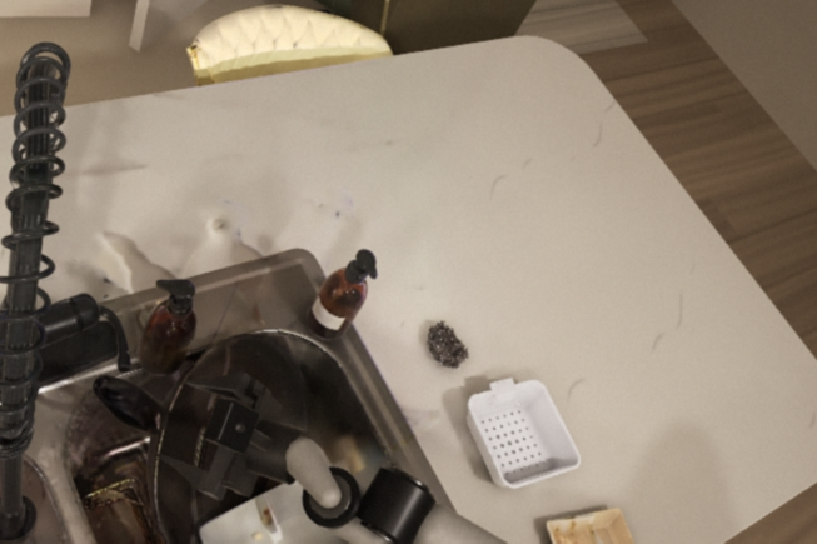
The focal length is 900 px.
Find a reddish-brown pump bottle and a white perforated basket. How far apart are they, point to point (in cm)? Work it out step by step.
Reddish-brown pump bottle: pixel (169, 340), depth ≈ 99.5 cm
White perforated basket: pixel (542, 427), depth ≈ 119.2 cm
Offset across the image ≈ 47.3 cm
Depth offset = 119.2 - 99.5 = 19.7 cm
Total distance = √(offset across the image² + depth offset²) = √(47.3² + 19.7²) = 51.2 cm
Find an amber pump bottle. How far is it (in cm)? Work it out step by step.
Position in the image: (334, 304)
Edge pixels: (316, 294), (355, 316)
Size in the image = √((355 - 316)² + (316 - 294)²) = 45 px
True size ≈ 5.6 cm
Distance = focal length · true size / size in the image = 900 · 5.6 / 45 = 112.0 cm
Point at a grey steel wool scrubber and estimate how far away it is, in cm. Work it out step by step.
Position in the image: (452, 355)
Edge pixels: (431, 326), (459, 365)
Size in the image = √((459 - 431)² + (365 - 326)²) = 48 px
True size ≈ 6.4 cm
Distance = focal length · true size / size in the image = 900 · 6.4 / 48 = 120.0 cm
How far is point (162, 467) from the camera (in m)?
1.082
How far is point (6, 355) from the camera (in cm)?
47.8
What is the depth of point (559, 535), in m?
1.121
